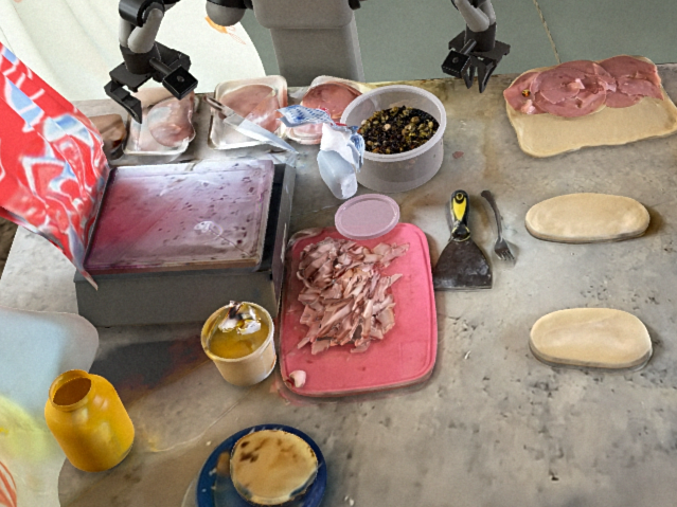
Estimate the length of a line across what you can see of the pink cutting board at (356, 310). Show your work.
Physical span ≈ 26.0 cm
Opposite edges: (280, 314), (435, 306)
Apparent span = √((435 − 280)² + (314 − 306)²) = 155 px
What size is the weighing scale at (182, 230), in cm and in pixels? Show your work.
Physical span ≈ 29.5 cm
Opposite edges: (94, 221), (267, 212)
Apparent span = √((267 − 94)² + (221 − 212)²) = 173 px
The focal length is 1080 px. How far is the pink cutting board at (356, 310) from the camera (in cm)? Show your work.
Distance = focal length × physical span / apparent span = 1080 × 26.0 / 155 = 181.2 cm
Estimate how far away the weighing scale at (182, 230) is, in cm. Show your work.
Distance = focal length × physical span / apparent span = 1080 × 29.5 / 173 = 184.2 cm
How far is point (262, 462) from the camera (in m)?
1.60
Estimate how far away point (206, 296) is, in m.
1.79
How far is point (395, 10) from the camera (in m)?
3.92
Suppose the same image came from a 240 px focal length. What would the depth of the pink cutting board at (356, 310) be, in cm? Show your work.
Distance = focal length × physical span / apparent span = 240 × 26.0 / 155 = 40.3 cm
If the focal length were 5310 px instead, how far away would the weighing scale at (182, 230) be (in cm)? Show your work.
Distance = focal length × physical span / apparent span = 5310 × 29.5 / 173 = 905.5 cm
